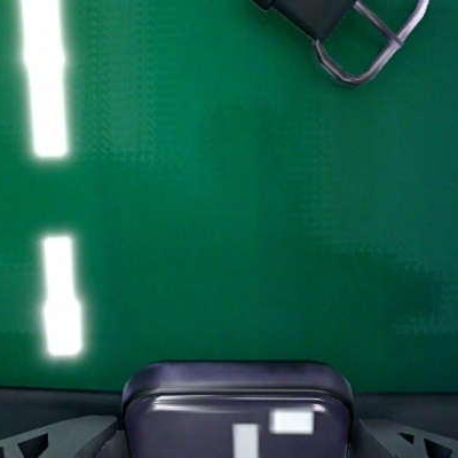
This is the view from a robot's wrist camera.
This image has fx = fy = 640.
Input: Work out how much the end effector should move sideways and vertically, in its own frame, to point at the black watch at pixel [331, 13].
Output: It's 1.7 centimeters to the right and 7.8 centimeters up.
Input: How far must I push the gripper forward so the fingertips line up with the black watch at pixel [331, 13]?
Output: Roughly 1.2 centimeters.
